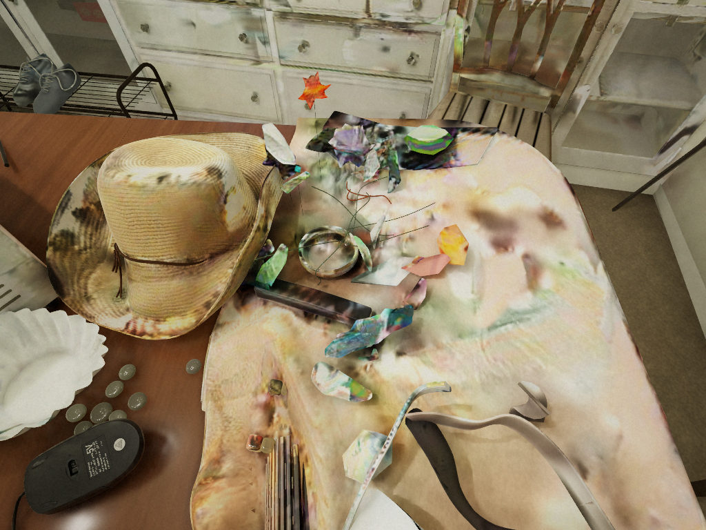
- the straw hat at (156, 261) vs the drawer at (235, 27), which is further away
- the drawer
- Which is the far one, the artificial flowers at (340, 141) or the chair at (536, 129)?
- the chair
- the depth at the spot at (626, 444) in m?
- 0.372 meters
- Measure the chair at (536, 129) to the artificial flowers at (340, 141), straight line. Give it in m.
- 0.998 meters
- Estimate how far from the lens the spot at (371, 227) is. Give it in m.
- 0.538 meters
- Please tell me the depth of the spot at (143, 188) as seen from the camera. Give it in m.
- 0.385 meters
